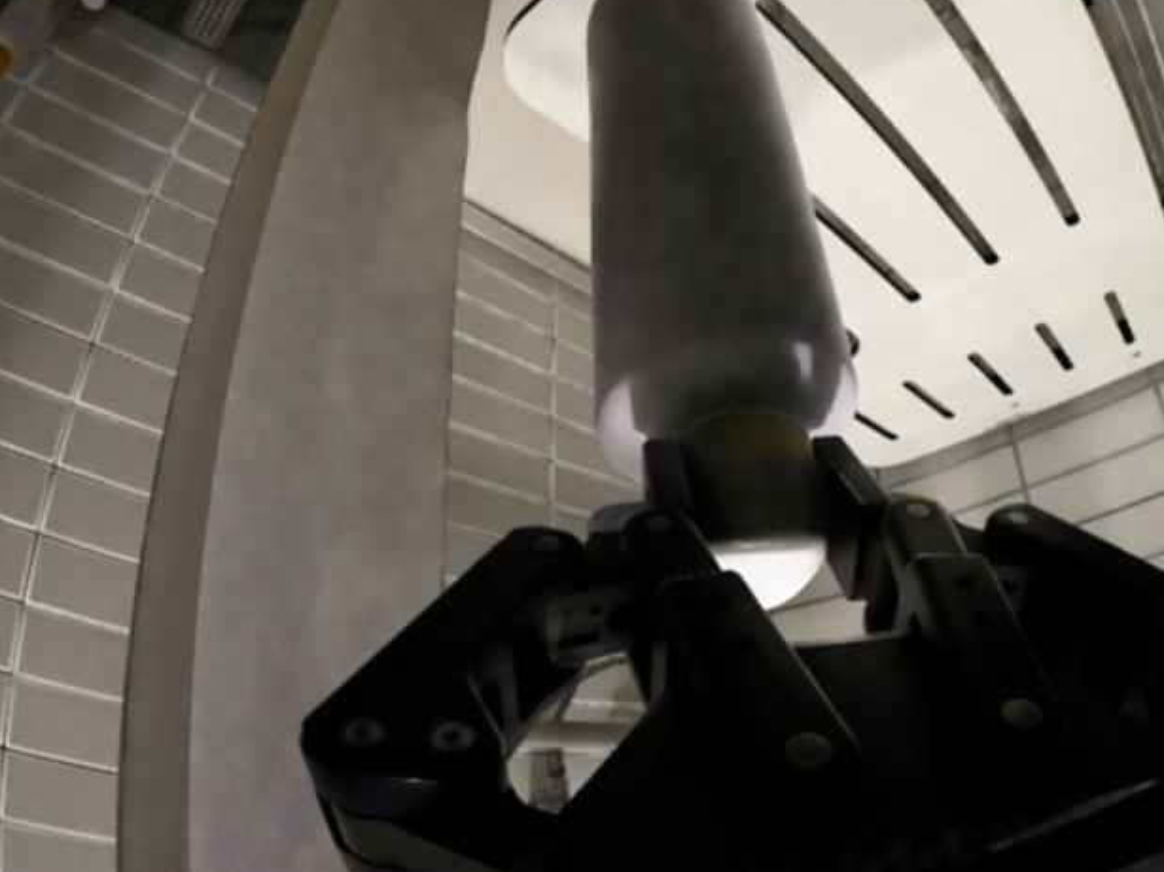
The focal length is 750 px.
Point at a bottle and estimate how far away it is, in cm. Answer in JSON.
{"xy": [723, 188], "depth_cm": 17.2}
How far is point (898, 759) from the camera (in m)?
0.07
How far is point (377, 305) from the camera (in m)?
0.39
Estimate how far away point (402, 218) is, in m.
0.42
